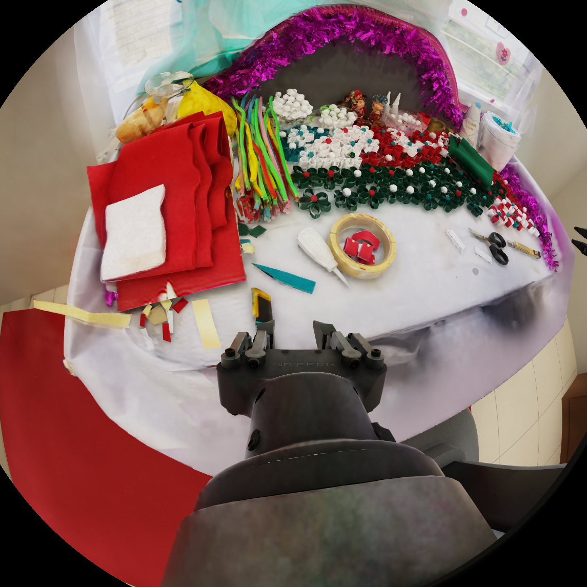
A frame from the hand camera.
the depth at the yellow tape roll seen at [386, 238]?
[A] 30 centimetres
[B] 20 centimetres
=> [A] 30 centimetres
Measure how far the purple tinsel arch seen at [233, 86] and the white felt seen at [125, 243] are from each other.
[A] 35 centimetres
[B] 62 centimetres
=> [A] 35 centimetres
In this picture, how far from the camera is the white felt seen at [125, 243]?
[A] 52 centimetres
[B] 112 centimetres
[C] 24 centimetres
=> [C] 24 centimetres
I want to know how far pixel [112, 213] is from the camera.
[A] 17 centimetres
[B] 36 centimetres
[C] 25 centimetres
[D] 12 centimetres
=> [C] 25 centimetres
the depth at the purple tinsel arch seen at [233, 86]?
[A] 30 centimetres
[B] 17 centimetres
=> [A] 30 centimetres
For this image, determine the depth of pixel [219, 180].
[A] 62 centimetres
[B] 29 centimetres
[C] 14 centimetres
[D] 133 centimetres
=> [B] 29 centimetres
